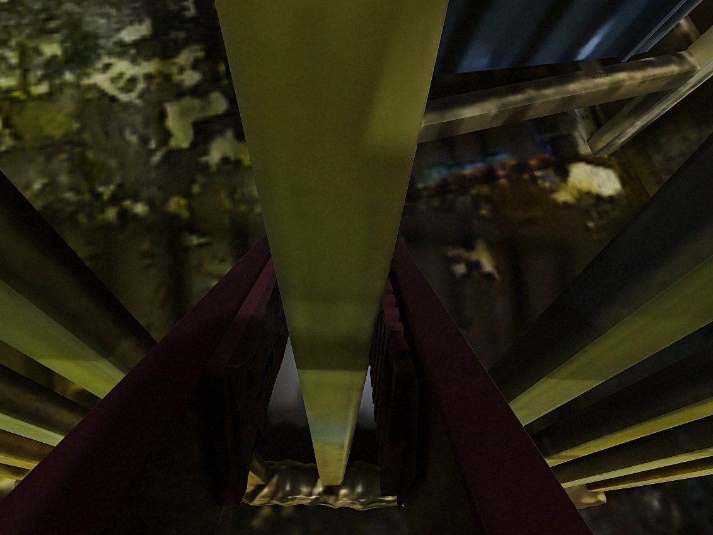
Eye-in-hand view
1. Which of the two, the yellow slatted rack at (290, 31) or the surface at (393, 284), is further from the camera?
the surface at (393, 284)
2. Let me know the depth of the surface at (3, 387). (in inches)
4in
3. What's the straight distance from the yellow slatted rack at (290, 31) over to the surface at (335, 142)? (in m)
0.01m
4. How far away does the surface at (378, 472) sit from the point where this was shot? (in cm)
27cm
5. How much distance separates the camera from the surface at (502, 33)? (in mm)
234mm
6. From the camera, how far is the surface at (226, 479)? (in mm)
38mm
